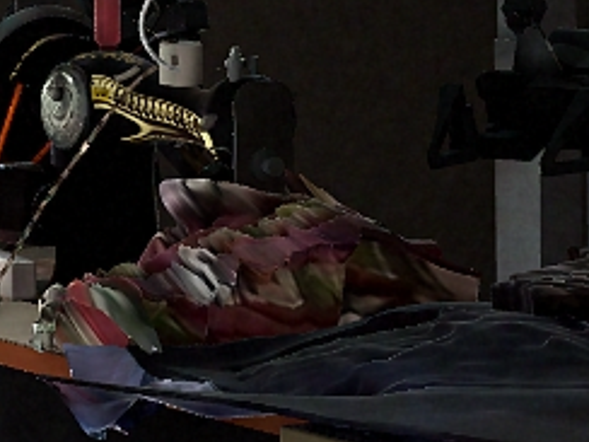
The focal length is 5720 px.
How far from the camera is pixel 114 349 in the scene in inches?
158.04

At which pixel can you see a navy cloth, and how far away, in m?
[413,358], 3.785 m

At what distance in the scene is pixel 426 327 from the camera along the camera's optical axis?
386.8 centimetres

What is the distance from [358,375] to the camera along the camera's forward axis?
3.792 metres

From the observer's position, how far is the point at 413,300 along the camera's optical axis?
13.162 ft

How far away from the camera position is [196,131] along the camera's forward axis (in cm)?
424.9

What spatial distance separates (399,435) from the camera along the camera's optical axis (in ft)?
12.115

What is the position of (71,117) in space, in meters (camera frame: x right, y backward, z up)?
(-0.171, -4.378, 0.079)

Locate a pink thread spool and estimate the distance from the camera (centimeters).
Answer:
[109, 35], 439.6 centimeters

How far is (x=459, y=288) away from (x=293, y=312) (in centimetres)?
11.8

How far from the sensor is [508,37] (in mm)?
5111

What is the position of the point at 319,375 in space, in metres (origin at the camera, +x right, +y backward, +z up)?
(0.017, -3.830, -0.103)

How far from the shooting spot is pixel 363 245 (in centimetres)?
401.2
